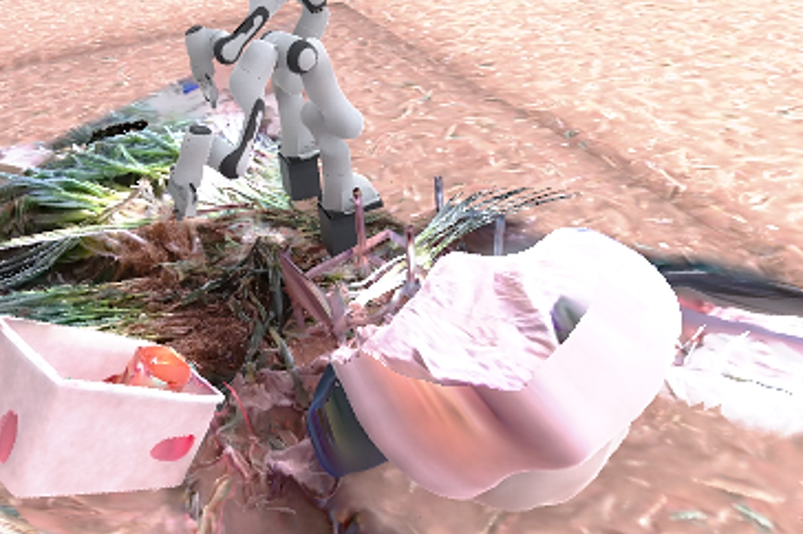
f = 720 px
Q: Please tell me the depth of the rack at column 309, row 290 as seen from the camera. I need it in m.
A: Approximately 2.19 m.
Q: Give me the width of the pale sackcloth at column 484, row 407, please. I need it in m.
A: Approximately 0.84 m.
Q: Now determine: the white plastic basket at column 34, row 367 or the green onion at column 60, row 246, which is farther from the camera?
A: The green onion.
